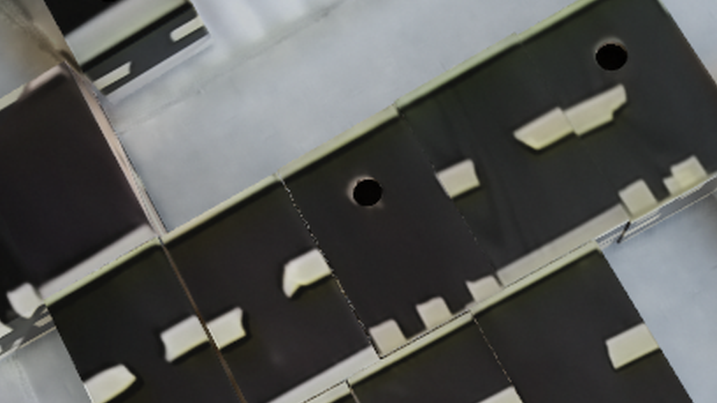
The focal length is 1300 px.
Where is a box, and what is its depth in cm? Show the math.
Position in the image: (364, 197)
Endpoints: (330, 264), (449, 196)
Size in pixels = sqrt((449 - 330)**2 + (264 - 196)**2) = 137 px
Real size ~ 13.2 cm
Distance = focal length * real size / size in pixels = 1300 * 13.2 / 137 = 125.3 cm
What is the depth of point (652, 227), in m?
1.32
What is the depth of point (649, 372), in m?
1.20
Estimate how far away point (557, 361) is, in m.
1.21
